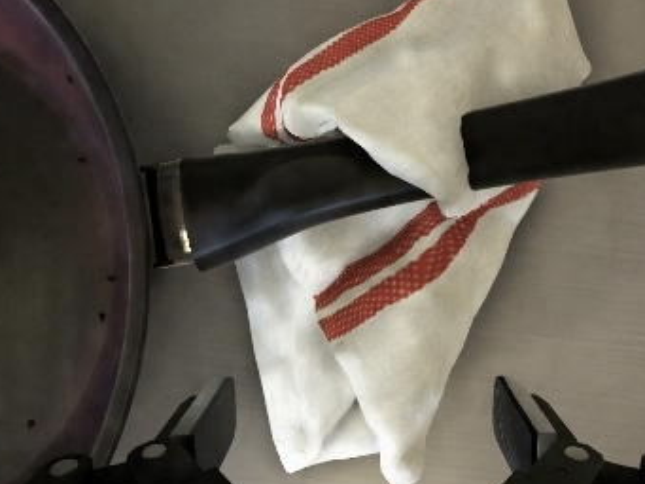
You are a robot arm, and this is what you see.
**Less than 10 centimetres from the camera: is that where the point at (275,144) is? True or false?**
False

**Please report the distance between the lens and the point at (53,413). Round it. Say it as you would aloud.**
Twenty-three centimetres

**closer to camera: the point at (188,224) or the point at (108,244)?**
The point at (188,224)

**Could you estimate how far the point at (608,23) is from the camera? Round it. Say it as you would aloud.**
Twenty-one centimetres

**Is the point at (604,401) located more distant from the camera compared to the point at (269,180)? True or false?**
True

